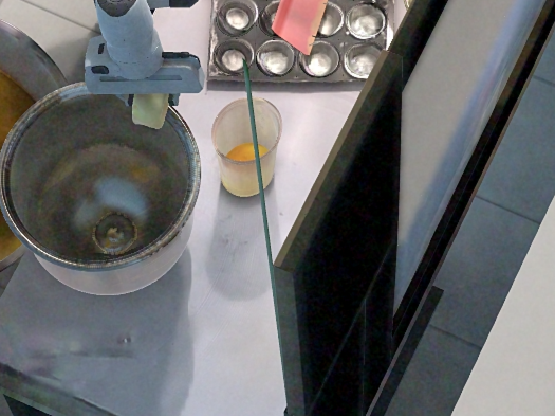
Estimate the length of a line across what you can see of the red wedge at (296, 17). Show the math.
Real size ~ 8.3 cm
Opposite edges: (277, 11), (319, 25)
Size in the image = sqrt((319 - 277)**2 + (25 - 11)**2) = 44 px
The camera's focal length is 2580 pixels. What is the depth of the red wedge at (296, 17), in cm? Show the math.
Depth = focal length * real size / size in the image = 2580 * 8.3 / 44 = 486.7 cm
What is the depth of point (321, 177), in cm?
327.7
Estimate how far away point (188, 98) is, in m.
4.809
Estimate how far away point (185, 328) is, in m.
4.629
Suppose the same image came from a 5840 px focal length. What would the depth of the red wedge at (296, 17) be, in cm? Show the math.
Depth = focal length * real size / size in the image = 5840 * 8.3 / 44 = 1101.6 cm
